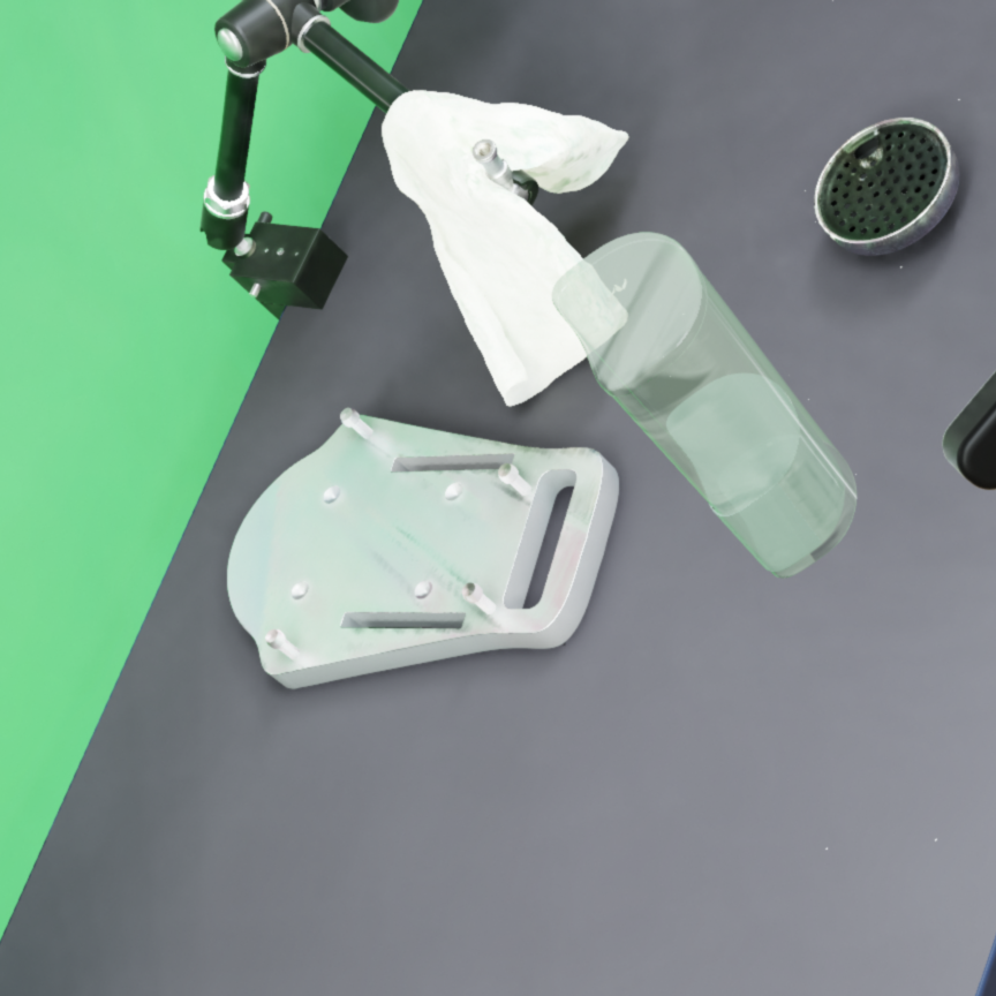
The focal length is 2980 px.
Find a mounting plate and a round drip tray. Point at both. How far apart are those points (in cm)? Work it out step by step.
Mounting plate: at (314, 605), depth ≈ 189.6 cm
Round drip tray: at (915, 229), depth ≈ 176.5 cm
Difference in the image plane ≈ 42.8 cm
Depth difference = 189.6 - 176.5 = 13.1 cm
Total distance = √(difference in the image plane² + depth difference²) = √(42.8² + 13.1²) = 44.8 cm
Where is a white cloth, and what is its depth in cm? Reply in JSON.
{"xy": [492, 269], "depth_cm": 184.4}
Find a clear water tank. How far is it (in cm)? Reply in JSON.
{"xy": [657, 374], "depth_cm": 157.6}
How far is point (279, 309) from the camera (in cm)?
209.5
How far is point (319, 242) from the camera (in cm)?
204.8
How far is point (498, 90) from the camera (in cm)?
207.1
